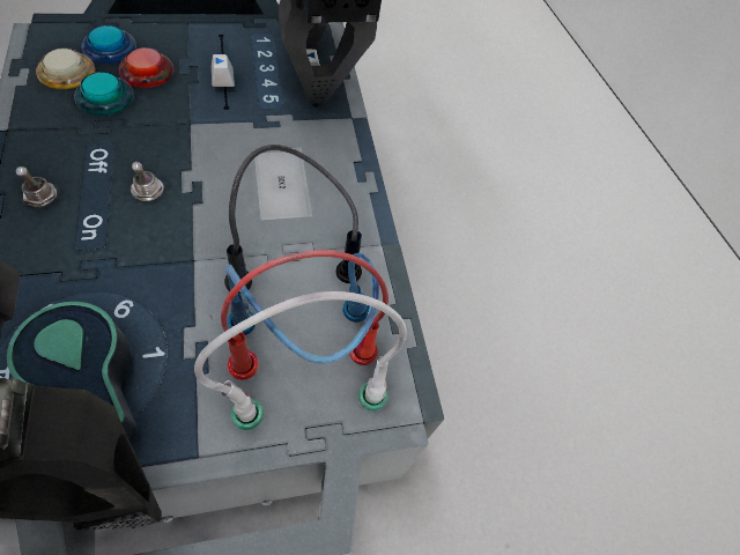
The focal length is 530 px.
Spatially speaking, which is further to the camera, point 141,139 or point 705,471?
point 705,471

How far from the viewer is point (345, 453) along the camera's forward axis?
234 mm

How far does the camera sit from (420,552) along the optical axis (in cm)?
29.6

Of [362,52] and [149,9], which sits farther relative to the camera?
[149,9]

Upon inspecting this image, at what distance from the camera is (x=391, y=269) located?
0.941 ft

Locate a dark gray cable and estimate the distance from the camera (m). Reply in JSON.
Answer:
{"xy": [232, 217], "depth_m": 0.215}

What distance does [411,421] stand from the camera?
24.5 cm

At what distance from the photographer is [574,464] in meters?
0.33

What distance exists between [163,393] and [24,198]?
0.442 ft

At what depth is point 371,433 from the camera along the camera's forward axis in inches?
9.44

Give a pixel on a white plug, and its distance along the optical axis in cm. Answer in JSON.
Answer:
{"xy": [378, 383], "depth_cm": 22.8}

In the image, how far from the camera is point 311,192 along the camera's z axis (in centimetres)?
30.8

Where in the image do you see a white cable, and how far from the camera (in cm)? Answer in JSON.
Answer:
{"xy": [393, 352], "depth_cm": 21.2}

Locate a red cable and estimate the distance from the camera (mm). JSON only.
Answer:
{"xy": [239, 287], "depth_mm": 189}

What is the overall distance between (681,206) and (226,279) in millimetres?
398

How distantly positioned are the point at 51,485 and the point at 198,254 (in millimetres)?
133

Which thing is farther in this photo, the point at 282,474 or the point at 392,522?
the point at 392,522

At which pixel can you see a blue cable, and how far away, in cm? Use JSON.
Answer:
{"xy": [322, 360], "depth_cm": 20.1}

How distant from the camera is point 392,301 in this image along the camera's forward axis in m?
0.28

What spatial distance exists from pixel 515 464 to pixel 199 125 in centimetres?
28.3

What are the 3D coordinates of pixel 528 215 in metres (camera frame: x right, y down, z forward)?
(0.129, -0.050, 0.434)

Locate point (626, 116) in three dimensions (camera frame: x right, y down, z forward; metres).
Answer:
(0.248, -0.156, 0.515)
